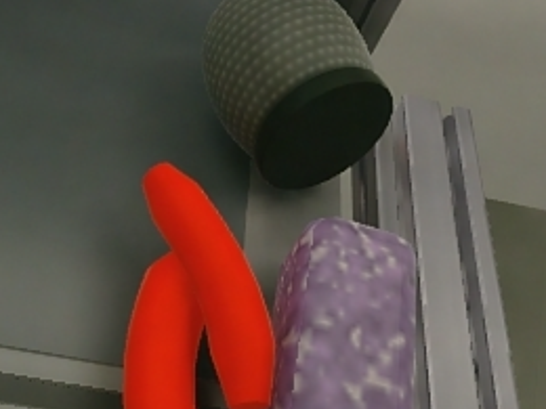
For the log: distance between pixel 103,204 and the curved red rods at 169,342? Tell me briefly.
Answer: Best guess: 0.076 m.
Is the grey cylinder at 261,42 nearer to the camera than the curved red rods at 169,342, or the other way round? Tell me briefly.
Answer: That's the curved red rods.
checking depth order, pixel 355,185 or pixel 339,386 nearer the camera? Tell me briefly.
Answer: pixel 339,386
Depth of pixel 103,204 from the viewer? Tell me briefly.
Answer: Maybe 0.214 m.
